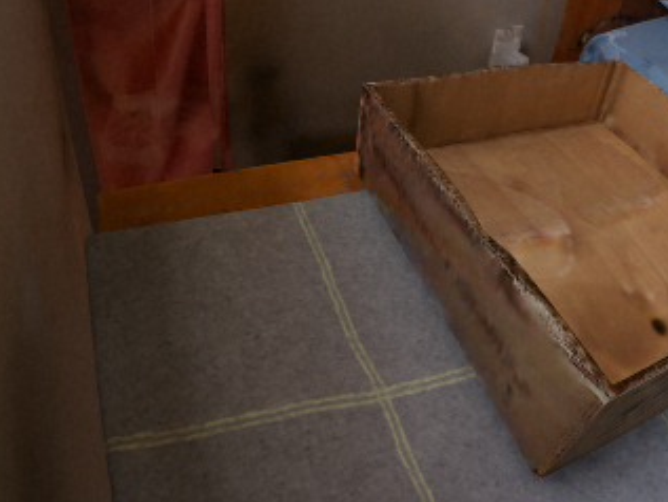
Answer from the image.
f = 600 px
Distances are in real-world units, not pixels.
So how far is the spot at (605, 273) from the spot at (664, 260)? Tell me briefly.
Straight line: 6 cm.
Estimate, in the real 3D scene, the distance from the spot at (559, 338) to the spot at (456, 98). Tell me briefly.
They're about 22 cm apart.
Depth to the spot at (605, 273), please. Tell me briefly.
35 cm or so.
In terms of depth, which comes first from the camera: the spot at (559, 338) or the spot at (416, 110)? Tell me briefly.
Pretty sure it's the spot at (559, 338).
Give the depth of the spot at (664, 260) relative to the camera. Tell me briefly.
Approximately 37 cm.
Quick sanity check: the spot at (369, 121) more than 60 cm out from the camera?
No
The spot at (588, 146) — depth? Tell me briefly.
46 cm, roughly.
